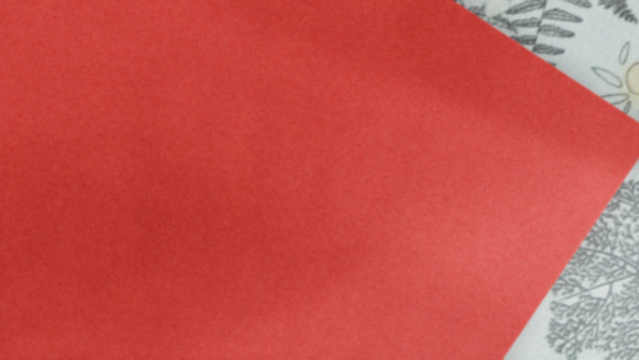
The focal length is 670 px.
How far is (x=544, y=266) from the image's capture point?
20.0 cm

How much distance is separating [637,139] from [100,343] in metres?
0.17

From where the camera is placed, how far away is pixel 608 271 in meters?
0.20

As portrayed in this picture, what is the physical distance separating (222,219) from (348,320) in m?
0.05

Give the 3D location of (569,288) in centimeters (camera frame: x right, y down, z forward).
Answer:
(7.6, 3.3, 20.4)

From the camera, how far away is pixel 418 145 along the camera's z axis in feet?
0.65

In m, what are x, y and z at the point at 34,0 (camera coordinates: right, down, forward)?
(-0.084, -0.053, 0.197)

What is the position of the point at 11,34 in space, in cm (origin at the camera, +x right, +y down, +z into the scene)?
(-9.1, -4.3, 19.7)

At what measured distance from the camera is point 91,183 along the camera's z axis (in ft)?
0.66

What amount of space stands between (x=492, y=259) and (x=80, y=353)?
0.13 m

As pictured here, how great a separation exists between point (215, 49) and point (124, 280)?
74 millimetres

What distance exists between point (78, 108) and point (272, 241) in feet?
0.23

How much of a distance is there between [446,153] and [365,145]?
0.02 m

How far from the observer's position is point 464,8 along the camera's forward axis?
19.6 centimetres

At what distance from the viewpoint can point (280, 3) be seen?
0.20m

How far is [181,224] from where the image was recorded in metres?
0.20

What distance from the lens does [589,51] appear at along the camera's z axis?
0.654 feet

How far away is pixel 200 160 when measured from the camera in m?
0.20
